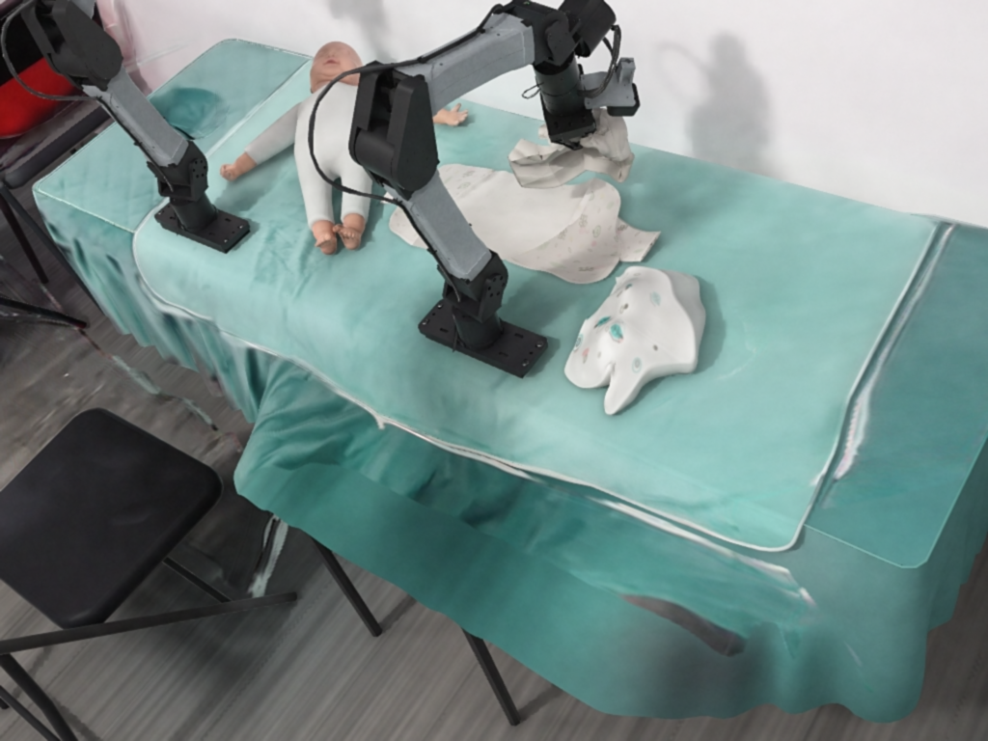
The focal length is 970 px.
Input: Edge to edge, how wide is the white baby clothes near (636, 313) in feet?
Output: around 0.5 ft
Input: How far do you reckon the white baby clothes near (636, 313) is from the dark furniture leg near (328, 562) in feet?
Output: around 2.4 ft
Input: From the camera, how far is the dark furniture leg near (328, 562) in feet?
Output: around 5.6 ft
